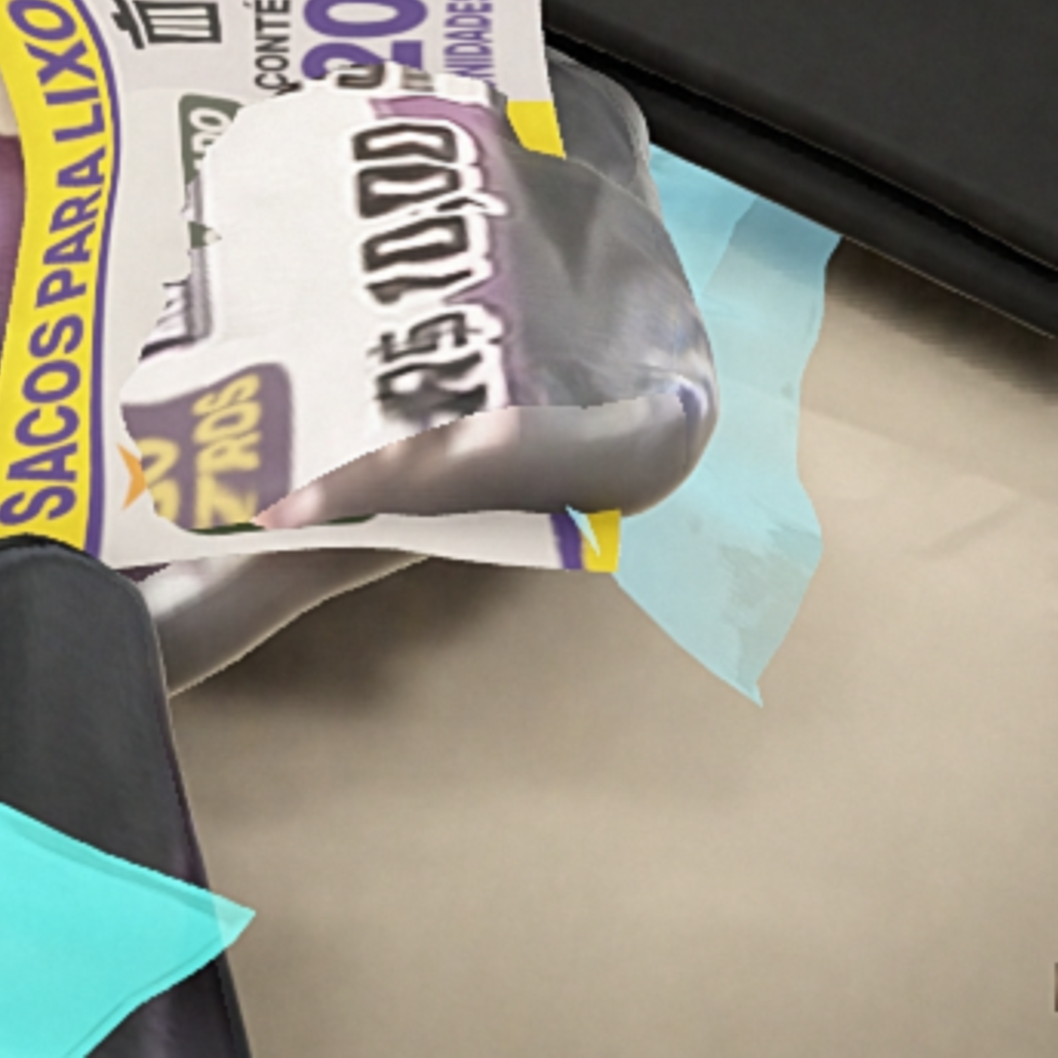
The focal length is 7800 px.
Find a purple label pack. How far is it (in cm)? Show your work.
Location: (361, 241)
Edges: (219, 242), (799, 421)
Size in the image = √((799 − 219)² + (421 − 242)²) = 607 px
Physical size ≈ 9.3 cm
Depth = focal length × physical size / size in the image = 7800 × 9.3 / 607 = 119.5 cm
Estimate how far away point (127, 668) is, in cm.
106.3
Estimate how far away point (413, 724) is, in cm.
114.3
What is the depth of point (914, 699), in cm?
114.8
